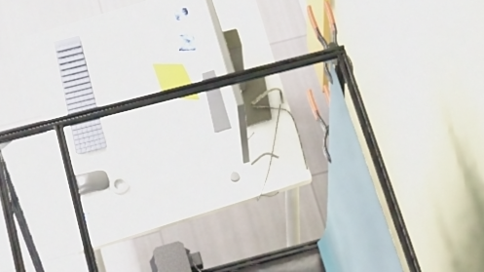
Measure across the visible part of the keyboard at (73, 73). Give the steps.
Actual span ≈ 8.2 cm
Opposite edges: (59, 77), (88, 70)
Apparent span = sqrt((88 - 59)^2 + (77 - 70)^2) = 30 px
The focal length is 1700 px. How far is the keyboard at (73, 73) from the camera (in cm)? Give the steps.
Distance = focal length * actual span / apparent span = 1700 * 8.2 / 30 = 464.7 cm
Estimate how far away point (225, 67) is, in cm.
434.6
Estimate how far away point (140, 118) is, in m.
4.712
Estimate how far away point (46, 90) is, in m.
4.758
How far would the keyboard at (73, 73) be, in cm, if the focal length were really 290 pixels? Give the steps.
Distance = focal length * actual span / apparent span = 290 * 8.2 / 30 = 79.3 cm
